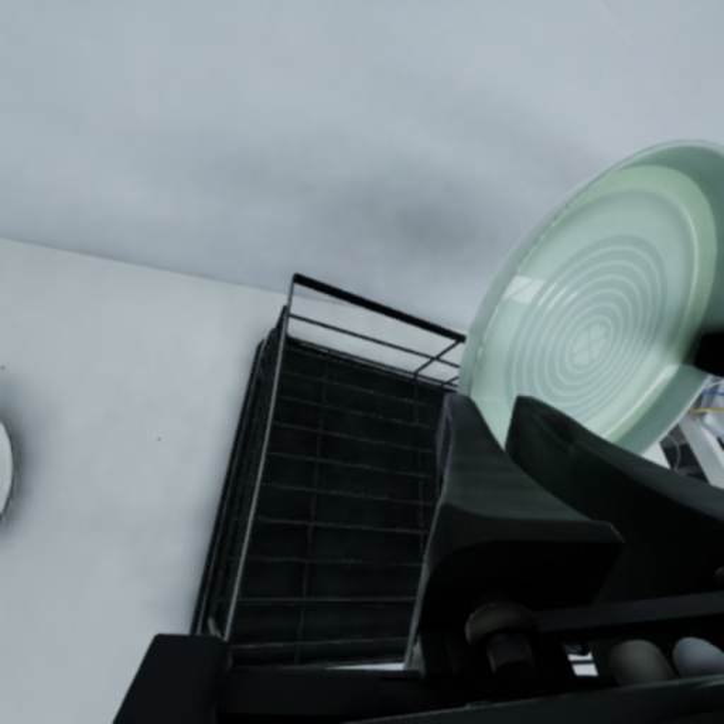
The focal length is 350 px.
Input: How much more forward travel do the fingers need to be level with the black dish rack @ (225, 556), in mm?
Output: 85 millimetres.
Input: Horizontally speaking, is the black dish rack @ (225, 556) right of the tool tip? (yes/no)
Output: No.
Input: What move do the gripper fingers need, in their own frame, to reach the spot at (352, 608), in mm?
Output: Left: 51 millimetres, down: 272 millimetres, forward: 95 millimetres.
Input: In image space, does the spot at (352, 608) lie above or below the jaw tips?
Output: Below.
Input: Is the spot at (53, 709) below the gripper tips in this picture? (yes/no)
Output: Yes.
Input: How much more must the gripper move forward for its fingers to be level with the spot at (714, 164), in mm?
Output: 71 millimetres.
